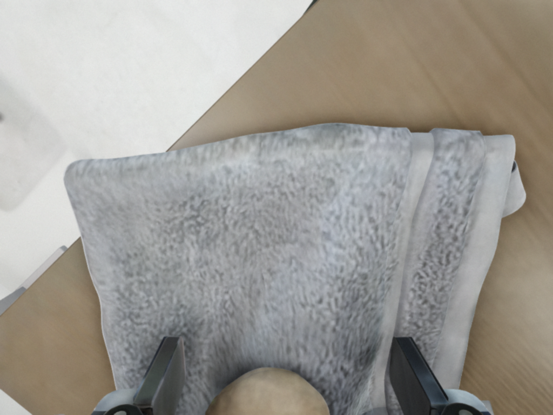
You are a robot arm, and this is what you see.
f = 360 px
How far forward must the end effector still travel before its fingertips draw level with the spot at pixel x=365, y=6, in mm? 15 mm
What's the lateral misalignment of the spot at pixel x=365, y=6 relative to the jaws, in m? 0.032 m to the right
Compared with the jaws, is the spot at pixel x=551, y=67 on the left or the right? Right
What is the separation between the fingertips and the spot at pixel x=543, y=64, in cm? 16.1 cm
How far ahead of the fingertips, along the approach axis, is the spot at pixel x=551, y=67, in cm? 1.4 cm
